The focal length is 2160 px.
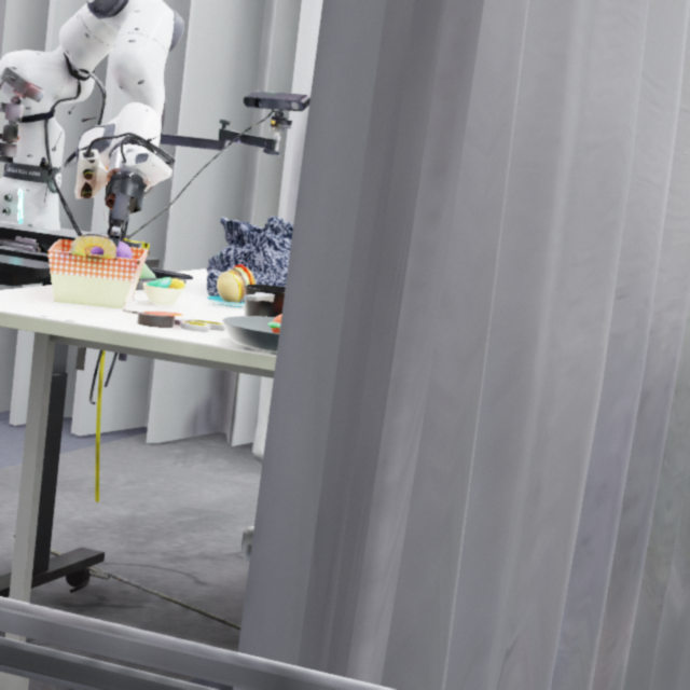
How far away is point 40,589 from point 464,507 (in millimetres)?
2636

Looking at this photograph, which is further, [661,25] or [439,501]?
[661,25]

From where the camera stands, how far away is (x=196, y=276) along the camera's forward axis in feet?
16.151

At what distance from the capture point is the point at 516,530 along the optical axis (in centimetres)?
288.2

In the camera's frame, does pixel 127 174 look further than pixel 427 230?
Yes

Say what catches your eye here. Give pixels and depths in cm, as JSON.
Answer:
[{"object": "basket", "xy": [69, 263], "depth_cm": 408.2}, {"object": "small cream bowl", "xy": [168, 297], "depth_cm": 423.7}]

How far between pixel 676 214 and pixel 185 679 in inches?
61.70

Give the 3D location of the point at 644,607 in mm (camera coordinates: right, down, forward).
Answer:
(547, 480, 3948)

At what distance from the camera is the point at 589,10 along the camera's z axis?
113.12 inches

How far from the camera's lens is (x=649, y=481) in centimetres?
360.5

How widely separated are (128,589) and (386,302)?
301.5cm

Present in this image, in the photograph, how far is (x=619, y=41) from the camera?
2.963 metres

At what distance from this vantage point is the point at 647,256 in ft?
10.874

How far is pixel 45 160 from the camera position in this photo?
4485mm

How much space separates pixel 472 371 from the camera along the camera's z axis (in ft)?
8.451

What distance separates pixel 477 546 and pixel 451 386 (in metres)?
0.325

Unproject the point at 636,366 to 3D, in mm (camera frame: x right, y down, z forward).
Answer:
(451, 33, 3342)
